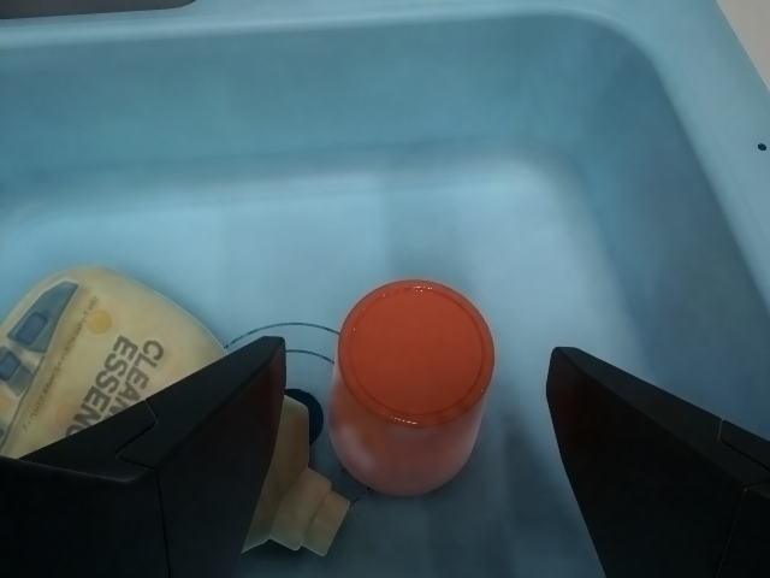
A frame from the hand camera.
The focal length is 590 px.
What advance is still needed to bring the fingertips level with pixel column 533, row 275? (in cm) approximately 7.3cm
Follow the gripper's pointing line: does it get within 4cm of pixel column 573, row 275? no
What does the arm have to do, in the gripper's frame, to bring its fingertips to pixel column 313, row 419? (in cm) left by 2.6cm; down by 4.0cm; forward by 4.2cm
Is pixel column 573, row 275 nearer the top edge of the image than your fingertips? yes
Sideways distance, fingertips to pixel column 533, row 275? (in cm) right by 4.0cm
